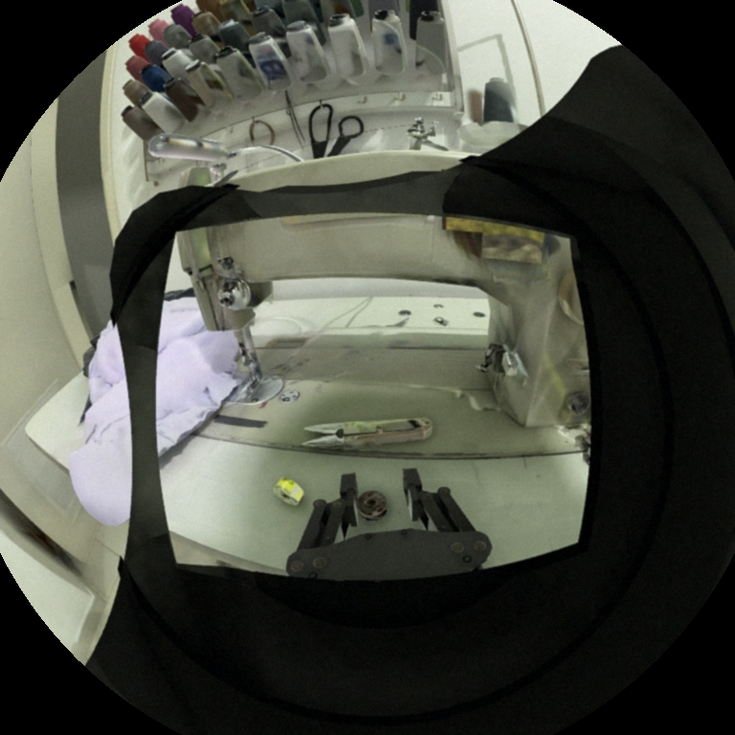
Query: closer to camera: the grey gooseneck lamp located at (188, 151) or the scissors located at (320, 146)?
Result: The grey gooseneck lamp
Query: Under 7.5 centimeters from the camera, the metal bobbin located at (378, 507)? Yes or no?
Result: No
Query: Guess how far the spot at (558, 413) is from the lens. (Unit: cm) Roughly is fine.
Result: 22 centimeters
